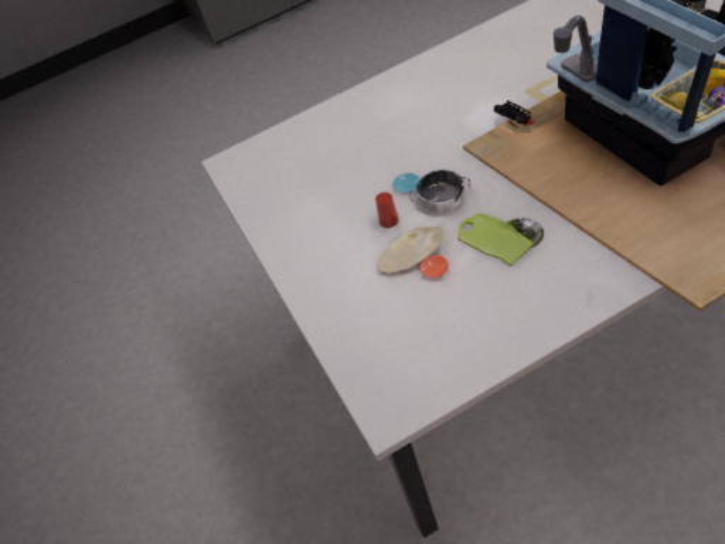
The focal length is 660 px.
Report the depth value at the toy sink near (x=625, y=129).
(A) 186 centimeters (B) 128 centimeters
(B)
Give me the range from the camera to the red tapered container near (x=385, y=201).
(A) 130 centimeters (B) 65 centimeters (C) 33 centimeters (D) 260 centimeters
(A)
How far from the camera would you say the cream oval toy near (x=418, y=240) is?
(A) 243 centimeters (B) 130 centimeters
(B)
